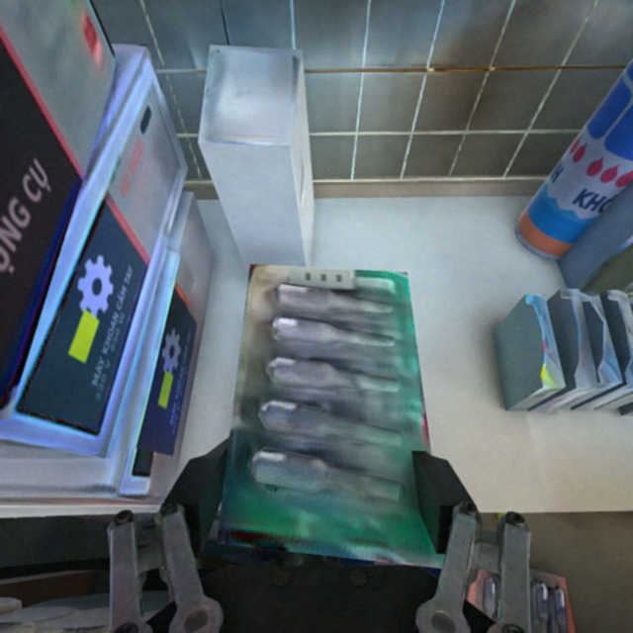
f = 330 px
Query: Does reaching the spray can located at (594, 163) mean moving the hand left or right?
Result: right
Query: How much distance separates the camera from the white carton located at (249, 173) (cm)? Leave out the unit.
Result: 19.9
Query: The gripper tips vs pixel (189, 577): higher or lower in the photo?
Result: higher
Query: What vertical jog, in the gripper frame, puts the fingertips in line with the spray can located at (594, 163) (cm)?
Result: up by 16.1
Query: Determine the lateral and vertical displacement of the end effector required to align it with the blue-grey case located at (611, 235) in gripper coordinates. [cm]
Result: right by 22.9, up by 10.9
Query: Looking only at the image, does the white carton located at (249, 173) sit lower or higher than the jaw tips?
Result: higher
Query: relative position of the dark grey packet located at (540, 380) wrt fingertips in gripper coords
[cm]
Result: right by 14.0, up by 1.7, forward by 3.1
